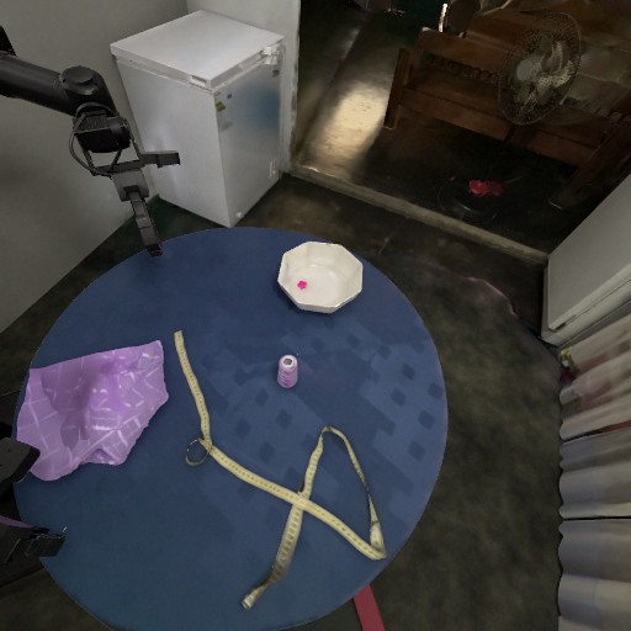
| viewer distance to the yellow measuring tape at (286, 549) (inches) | 25.5 |
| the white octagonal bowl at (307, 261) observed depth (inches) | 40.0 |
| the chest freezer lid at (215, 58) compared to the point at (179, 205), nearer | chest freezer lid at (215, 58) |
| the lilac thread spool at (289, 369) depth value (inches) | 29.1 |
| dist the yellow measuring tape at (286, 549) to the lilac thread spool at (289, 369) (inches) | 13.5 |
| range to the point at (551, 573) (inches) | 50.8 |
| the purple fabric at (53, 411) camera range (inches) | 28.6 |
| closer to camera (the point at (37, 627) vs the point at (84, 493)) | point at (84, 493) |
